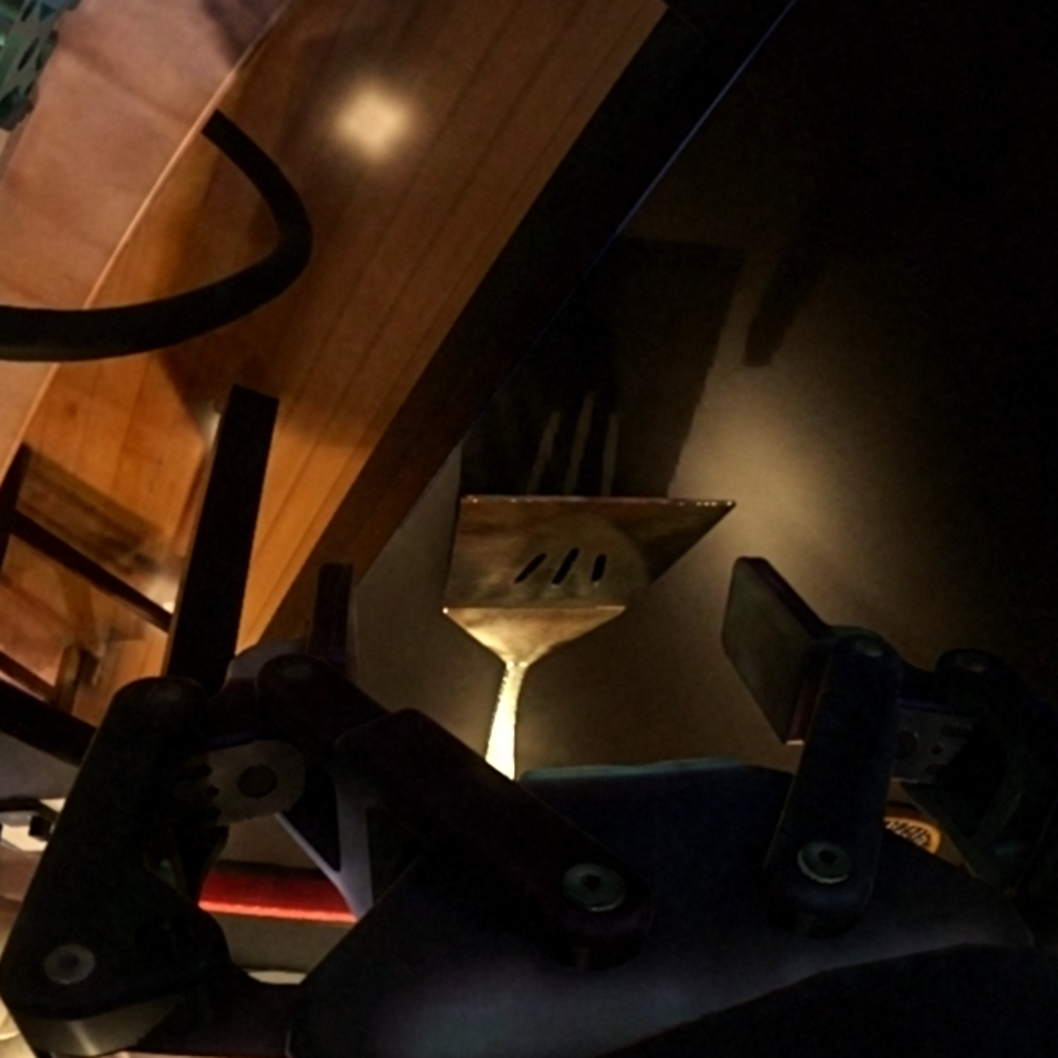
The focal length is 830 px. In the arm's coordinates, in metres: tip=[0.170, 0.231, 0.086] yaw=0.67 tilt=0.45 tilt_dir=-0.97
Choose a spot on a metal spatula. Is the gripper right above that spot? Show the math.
Metal spatula: pixel (520, 612)
Spot straight below the gripper: (538, 547)
Error right in the picture ≈ 0.005 m (as if seen from straight overhead; perspective puts the point's pixel left of the landing spot)
Error up in the picture ≈ -0.063 m
Picture right, in the arm's axes = (cos(yaw), sin(yaw)) = (cos(0.67), sin(0.67)) = (0.784, 0.621)
Picture up, in the arm's axes = (-sin(yaw), cos(yaw)) = (-0.621, 0.784)
Move = error right * picture right + error up * picture up = 0.005 * (0.784, 0.621) + (-0.063) * (-0.621, 0.784) = (0.043, -0.046) m
Target = tip + move = (0.170, 0.231) + (0.043, -0.046) = (0.213, 0.185) m
Distance to move = sqrt(0.043^2 + (-0.046)^2) = 0.063 m
Lined up (within 0.02 m)? 0.063 >= 0.02, so no
